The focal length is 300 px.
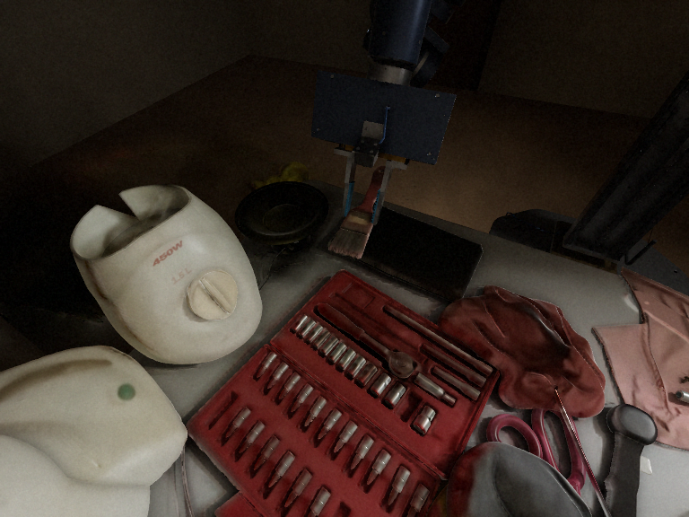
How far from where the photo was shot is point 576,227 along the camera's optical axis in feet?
2.77

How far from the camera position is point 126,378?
11.47 inches

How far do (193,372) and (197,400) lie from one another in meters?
0.04

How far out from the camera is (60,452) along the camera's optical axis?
0.22 m

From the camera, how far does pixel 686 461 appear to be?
295mm

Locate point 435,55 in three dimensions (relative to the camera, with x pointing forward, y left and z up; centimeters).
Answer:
(54.5, -16.4, 36.7)

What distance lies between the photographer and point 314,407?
329 millimetres

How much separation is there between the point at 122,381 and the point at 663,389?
0.56 m

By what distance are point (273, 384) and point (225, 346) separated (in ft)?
0.23

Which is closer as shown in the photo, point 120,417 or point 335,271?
point 120,417

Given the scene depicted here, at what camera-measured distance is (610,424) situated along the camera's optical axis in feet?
1.02

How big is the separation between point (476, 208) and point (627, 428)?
1496 mm

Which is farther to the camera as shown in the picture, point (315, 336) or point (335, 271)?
point (335, 271)

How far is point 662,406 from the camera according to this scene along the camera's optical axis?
1.057ft

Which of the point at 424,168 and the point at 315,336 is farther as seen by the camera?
the point at 424,168

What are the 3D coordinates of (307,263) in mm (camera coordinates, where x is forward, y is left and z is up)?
(473, 58, -8)

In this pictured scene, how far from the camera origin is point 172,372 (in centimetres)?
37.4
